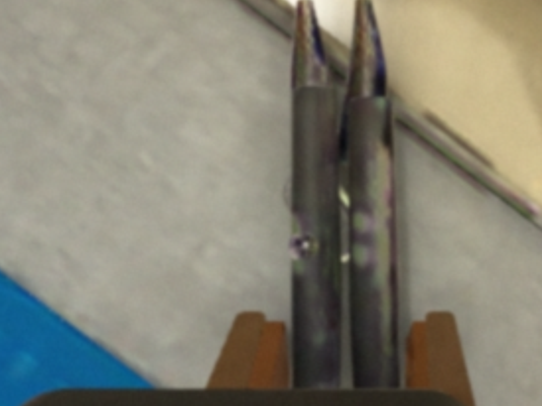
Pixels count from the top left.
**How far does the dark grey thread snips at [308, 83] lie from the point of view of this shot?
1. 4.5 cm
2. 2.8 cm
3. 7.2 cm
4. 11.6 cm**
4

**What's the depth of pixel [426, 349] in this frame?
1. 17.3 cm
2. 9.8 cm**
2

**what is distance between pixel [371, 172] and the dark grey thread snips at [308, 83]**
1.9 cm

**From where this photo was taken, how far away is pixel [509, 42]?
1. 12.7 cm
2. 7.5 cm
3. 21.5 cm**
1

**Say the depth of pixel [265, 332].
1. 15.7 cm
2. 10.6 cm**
2

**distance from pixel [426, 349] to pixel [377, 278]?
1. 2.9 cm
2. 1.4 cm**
2

